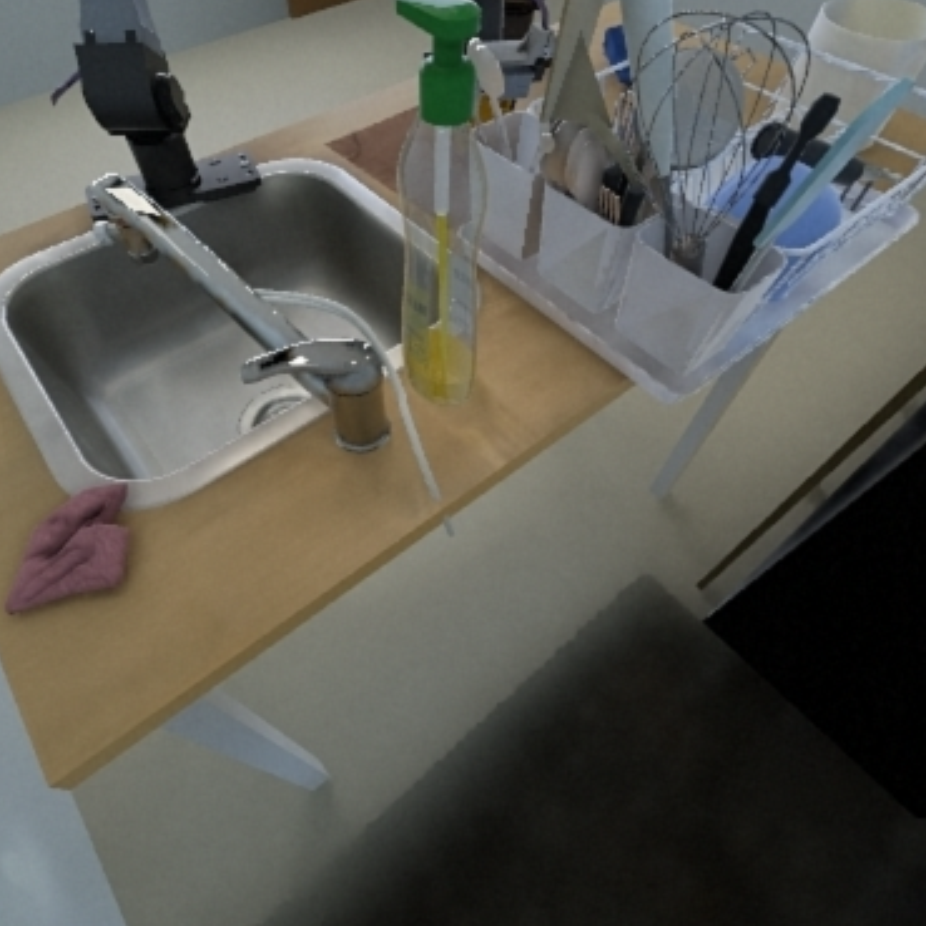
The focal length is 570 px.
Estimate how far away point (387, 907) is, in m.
1.04
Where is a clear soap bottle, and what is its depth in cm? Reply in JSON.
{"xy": [445, 332], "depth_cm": 43.1}
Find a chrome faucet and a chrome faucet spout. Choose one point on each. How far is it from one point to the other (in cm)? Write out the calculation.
Chrome faucet: at (362, 375), depth ≈ 41.3 cm
Chrome faucet spout: at (184, 247), depth ≈ 43.7 cm
Difference across the image ≈ 17.4 cm
Depth difference = 43.7 - 41.3 = 2.4 cm
Straight-line distance = √(difference across the image² + depth difference²) = √(17.4² + 2.4²) = 17.6 cm
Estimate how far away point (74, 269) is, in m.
0.64
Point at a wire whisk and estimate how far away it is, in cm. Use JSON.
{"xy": [686, 254], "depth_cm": 41.6}
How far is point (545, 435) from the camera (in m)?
0.49
